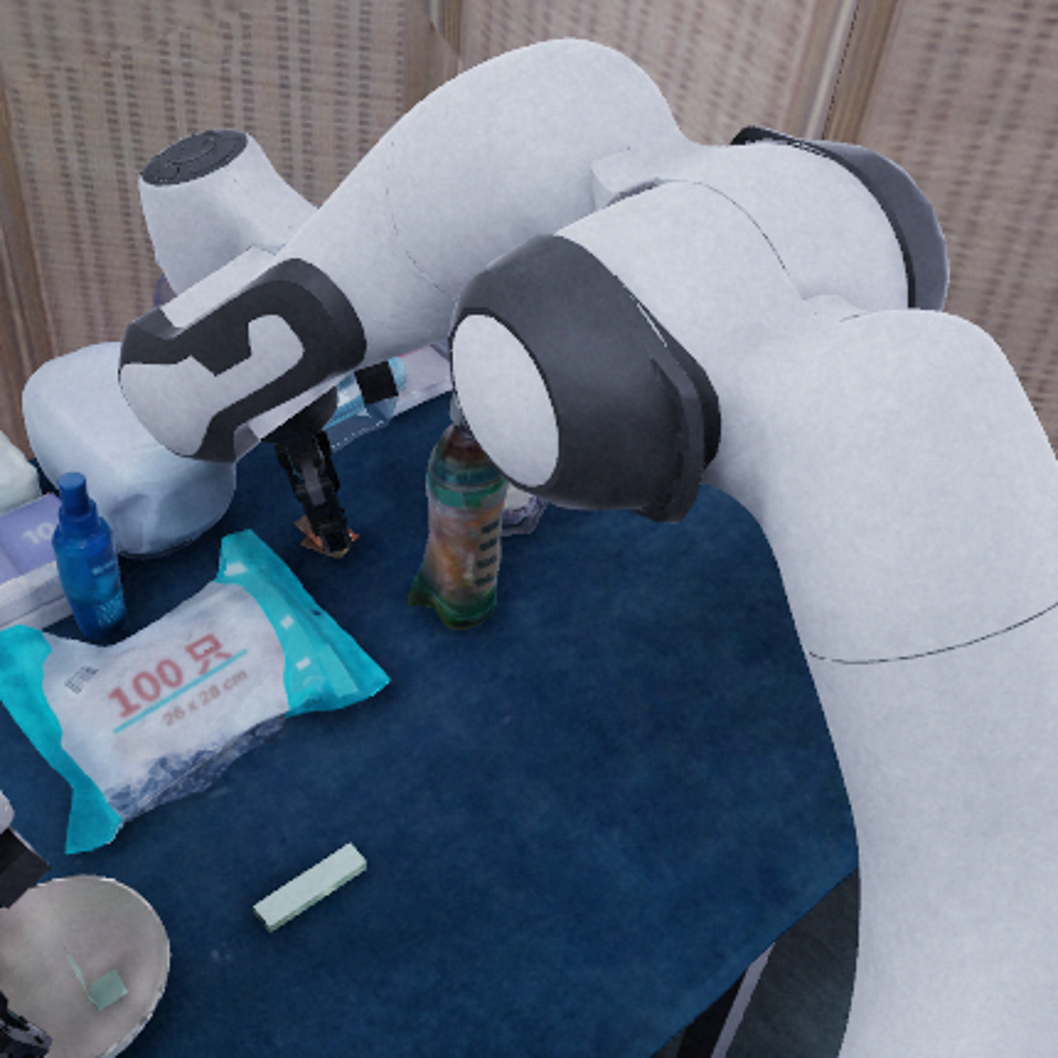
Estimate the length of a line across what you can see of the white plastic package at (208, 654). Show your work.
Physical span ≈ 21.9 cm
Edges: (34, 746), (313, 600)
Apparent span = √((313 − 34)² + (746 − 600)²) = 315 px
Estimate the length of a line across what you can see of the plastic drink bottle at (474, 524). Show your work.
Physical span ≈ 5.4 cm
Edges: (428, 517), (501, 528)
Apparent span = √((501 − 428)² + (528 − 517)²) = 74 px
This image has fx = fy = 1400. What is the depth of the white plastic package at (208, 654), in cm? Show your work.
Distance = focal length × physical span ÷ apparent span = 1400 × 21.9 ÷ 315 = 97.3 cm
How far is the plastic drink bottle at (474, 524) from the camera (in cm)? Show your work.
Distance = focal length × physical span ÷ apparent span = 1400 × 5.4 ÷ 74 = 102.2 cm
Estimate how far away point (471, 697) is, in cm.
106.5
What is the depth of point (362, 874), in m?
0.947
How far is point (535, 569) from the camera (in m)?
1.168
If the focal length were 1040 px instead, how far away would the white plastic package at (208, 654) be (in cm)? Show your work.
Distance = focal length × physical span ÷ apparent span = 1040 × 21.9 ÷ 315 = 72.3 cm
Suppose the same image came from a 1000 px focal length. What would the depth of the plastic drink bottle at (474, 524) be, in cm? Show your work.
Distance = focal length × physical span ÷ apparent span = 1000 × 5.4 ÷ 74 = 73.0 cm
